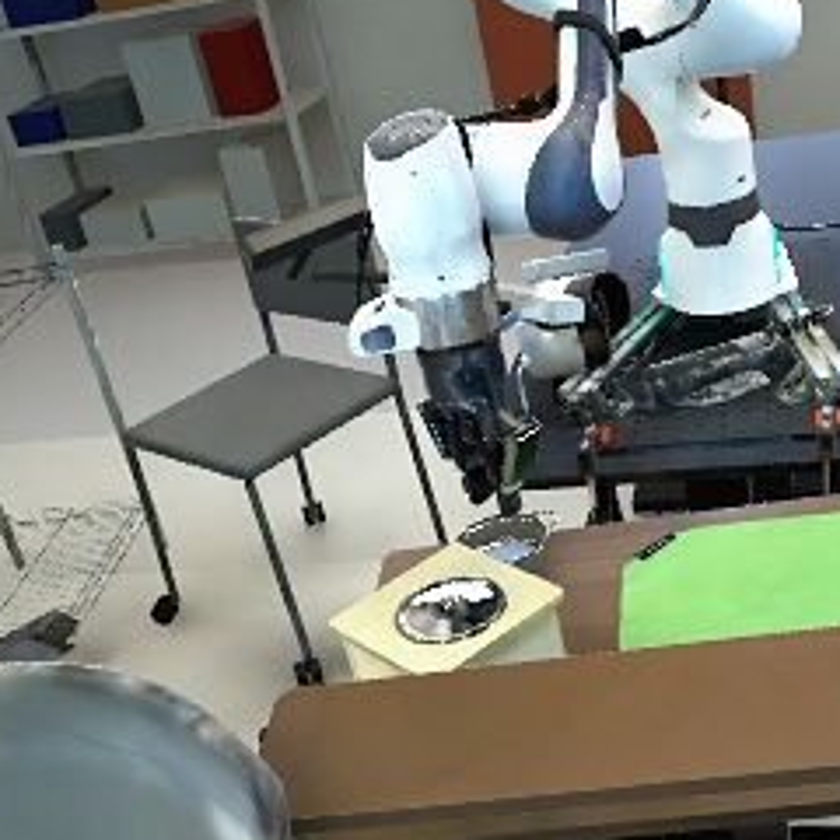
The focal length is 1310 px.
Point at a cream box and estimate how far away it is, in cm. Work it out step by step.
Pixel: (523, 610)
Edge pixels: (329, 621), (563, 594)
Span in the image = sqrt((563 - 329)**2 + (621 - 594)**2) = 236 px
Physical span ~ 20.4 cm
Distance = focal length * physical span / span in the image = 1310 * 20.4 / 236 = 113.2 cm
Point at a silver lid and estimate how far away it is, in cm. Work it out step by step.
Pixel: (467, 607)
Edge pixels: (399, 609), (506, 609)
Span in the image = 506 - 399 = 107 px
Physical span ~ 9.6 cm
Distance = focal length * physical span / span in the image = 1310 * 9.6 / 107 = 117.5 cm
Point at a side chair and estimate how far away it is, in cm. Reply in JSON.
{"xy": [250, 439], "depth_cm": 241.3}
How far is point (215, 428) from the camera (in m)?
2.485
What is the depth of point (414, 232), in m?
1.037
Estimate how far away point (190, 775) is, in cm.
89.3
